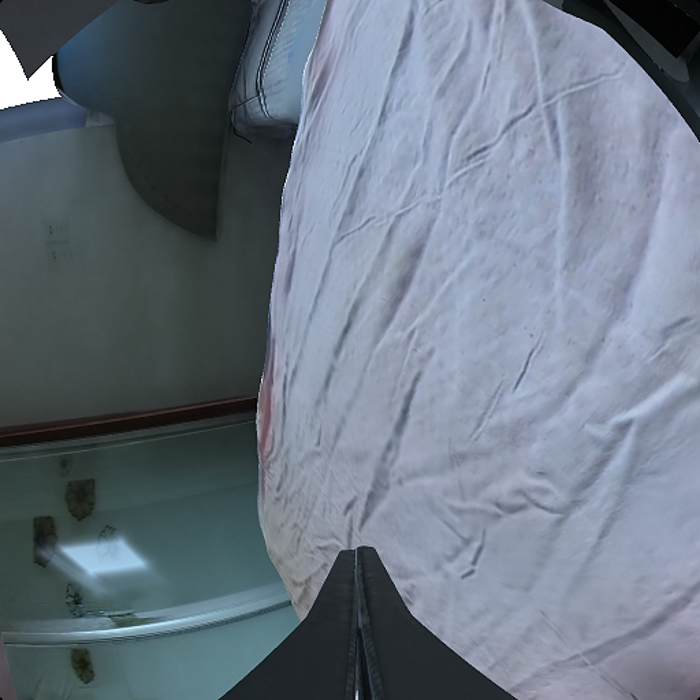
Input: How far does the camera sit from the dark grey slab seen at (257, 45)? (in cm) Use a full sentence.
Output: Relative to the camera, the dark grey slab seen at (257, 45) sits at a depth of 51.9 cm.
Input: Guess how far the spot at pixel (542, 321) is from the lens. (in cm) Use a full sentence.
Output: The distance between the lens and the spot at pixel (542, 321) is 12.8 cm.
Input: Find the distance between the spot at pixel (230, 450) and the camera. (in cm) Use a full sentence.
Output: The spot at pixel (230, 450) is at a depth of 130.5 cm.
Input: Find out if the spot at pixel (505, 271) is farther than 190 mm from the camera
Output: no
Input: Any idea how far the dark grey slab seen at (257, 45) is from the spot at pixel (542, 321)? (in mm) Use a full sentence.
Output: Measured in 3D, the distance from the dark grey slab seen at (257, 45) to the spot at pixel (542, 321) is 820 mm.
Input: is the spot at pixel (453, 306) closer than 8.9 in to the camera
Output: yes
